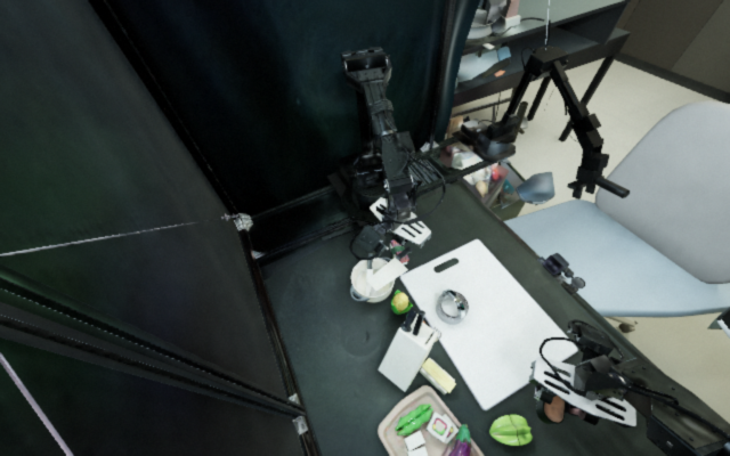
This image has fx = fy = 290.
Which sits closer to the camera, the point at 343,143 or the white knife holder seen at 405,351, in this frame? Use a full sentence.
Of the point at 343,143 and the white knife holder seen at 405,351, the shallower in depth is the white knife holder seen at 405,351.
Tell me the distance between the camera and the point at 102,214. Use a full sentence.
In camera coordinates, the point at 102,214 has a depth of 265 millimeters.
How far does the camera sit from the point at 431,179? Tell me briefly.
The depth of the point at 431,179 is 1046 millimeters.
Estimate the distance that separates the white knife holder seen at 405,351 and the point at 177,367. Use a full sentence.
In the real scene, the white knife holder seen at 405,351 and the point at 177,367 are separated by 458 millimeters, point to point.
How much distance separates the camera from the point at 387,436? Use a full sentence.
The range from the camera to the point at 387,436 is 596 millimeters.
